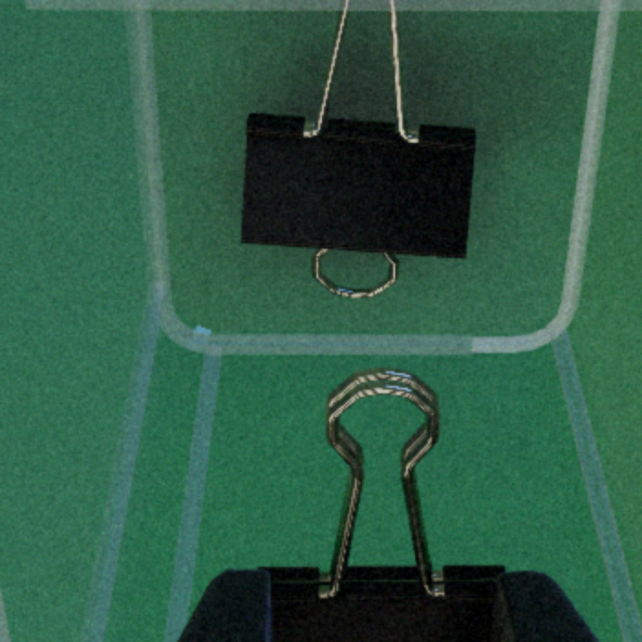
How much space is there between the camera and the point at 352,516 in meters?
0.091

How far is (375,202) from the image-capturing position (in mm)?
135

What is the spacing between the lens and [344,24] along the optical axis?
13.0cm

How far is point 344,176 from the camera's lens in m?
0.135

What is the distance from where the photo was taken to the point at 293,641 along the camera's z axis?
0.096m

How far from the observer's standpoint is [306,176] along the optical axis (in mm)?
135

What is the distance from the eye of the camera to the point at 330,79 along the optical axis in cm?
13.2

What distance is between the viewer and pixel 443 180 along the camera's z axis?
13.4cm
